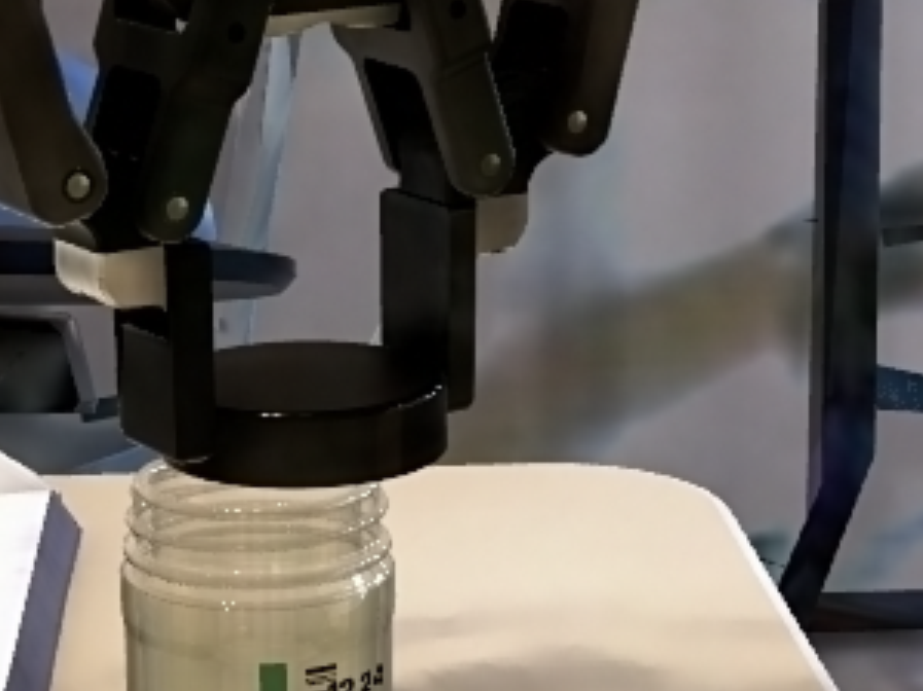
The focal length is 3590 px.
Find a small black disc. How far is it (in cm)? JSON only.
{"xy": [263, 405], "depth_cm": 60.0}
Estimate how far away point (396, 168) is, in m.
0.632
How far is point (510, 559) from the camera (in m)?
0.917
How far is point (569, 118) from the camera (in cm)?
62.4
